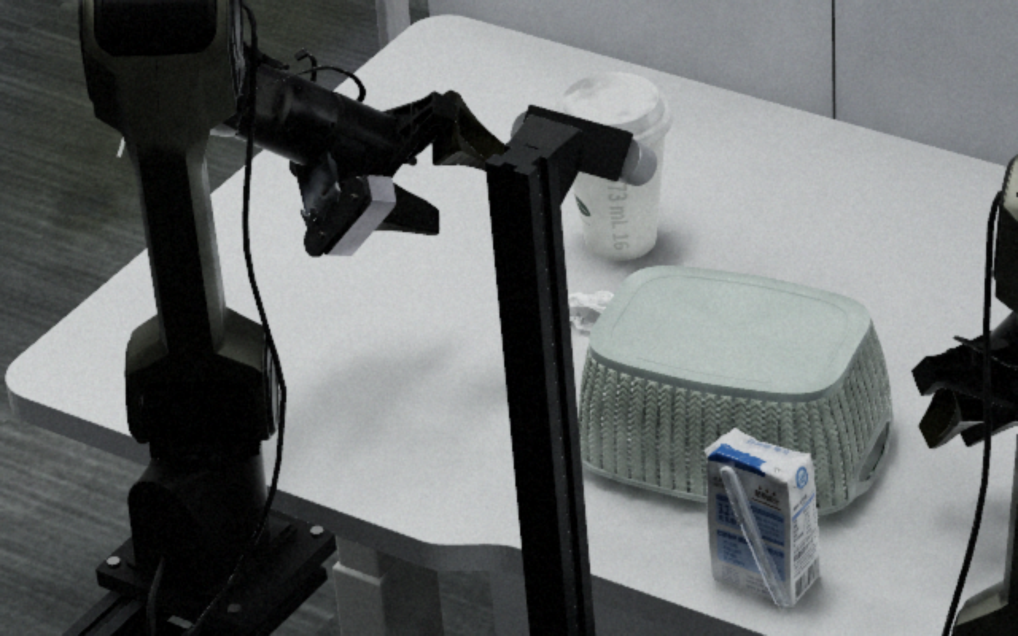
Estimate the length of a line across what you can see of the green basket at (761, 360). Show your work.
Real span ≈ 22.0 cm
Opposite edges: (583, 370), (892, 408)
Span in pixels = √((892 - 583)² + (408 - 370)²) = 311 px
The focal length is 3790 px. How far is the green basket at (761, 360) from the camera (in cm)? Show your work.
Depth = focal length × real span / span in pixels = 3790 × 22.0 / 311 = 268.1 cm
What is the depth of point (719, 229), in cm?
292.0
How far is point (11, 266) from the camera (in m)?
4.281
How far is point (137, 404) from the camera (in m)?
2.493
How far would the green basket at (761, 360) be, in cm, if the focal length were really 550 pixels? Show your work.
Depth = focal length × real span / span in pixels = 550 × 22.0 / 311 = 38.9 cm
